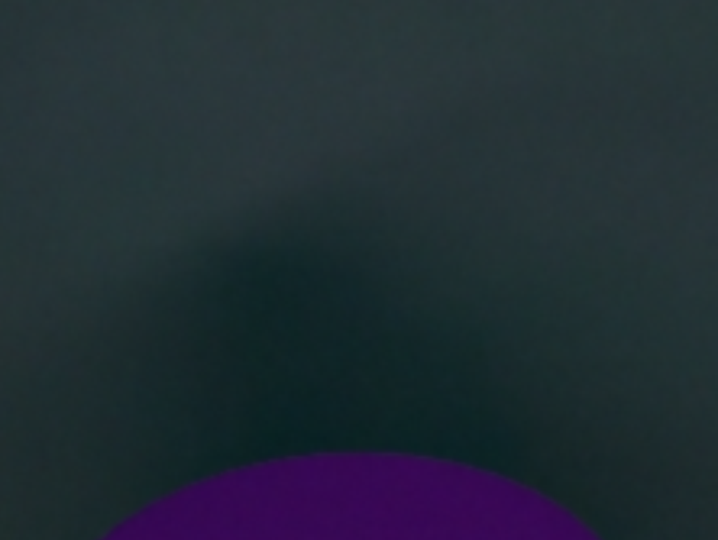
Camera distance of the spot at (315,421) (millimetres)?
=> 179 millimeters
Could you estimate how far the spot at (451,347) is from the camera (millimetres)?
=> 177 millimeters
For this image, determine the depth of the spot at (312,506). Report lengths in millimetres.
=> 96 millimeters
